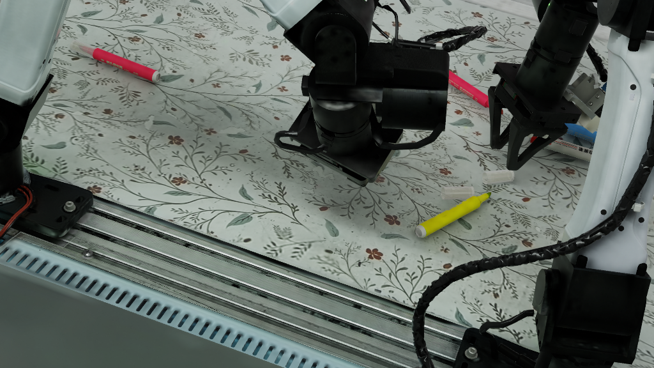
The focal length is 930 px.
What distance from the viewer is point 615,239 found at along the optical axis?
765 millimetres

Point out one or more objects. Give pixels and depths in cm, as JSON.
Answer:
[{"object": "red pen", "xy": [475, 92], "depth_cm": 125.6}, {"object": "clear pen cap", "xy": [463, 195], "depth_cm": 108.1}, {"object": "yellow pen", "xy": [449, 216], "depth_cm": 104.1}]

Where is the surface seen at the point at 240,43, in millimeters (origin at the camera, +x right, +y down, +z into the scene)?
(-122, -198, 1304)

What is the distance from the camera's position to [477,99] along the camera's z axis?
1254mm

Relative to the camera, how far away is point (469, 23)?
1.440 m

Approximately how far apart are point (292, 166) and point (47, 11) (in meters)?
0.374

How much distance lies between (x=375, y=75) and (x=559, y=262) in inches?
9.06

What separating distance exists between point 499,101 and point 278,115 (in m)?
0.281

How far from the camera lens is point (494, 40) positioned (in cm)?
140.7

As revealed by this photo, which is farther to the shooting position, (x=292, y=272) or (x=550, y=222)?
(x=550, y=222)

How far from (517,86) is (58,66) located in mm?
585

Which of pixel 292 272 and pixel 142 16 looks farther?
pixel 142 16

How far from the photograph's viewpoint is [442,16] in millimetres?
1446

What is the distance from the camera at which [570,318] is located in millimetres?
787

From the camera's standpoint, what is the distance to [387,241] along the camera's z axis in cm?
101.6

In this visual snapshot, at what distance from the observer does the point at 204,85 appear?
1208mm

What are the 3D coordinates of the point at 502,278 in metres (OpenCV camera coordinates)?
(0.189, 0.101, 0.994)

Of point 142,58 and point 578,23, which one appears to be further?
point 142,58
